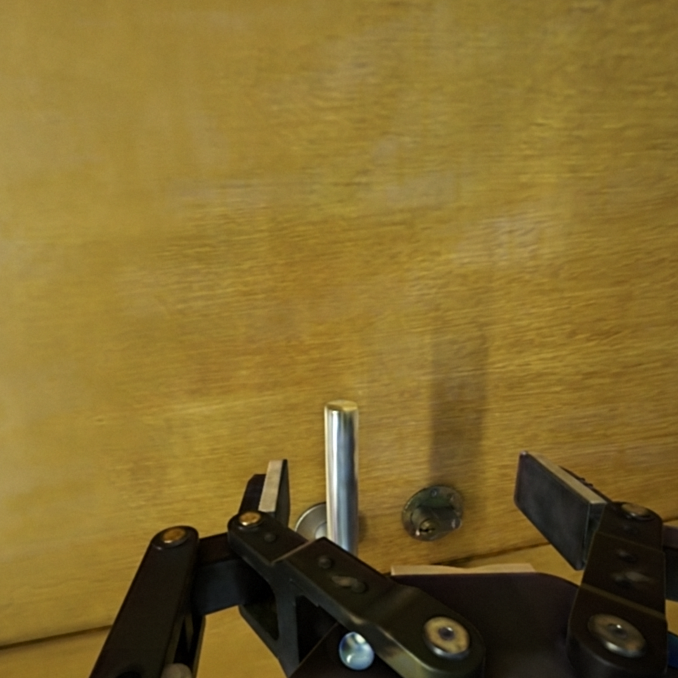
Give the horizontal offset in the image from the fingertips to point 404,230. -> Right by 21 millimeters.
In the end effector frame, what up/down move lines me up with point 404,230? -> Up by 104 millimeters.
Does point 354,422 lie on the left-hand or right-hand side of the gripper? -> Left.
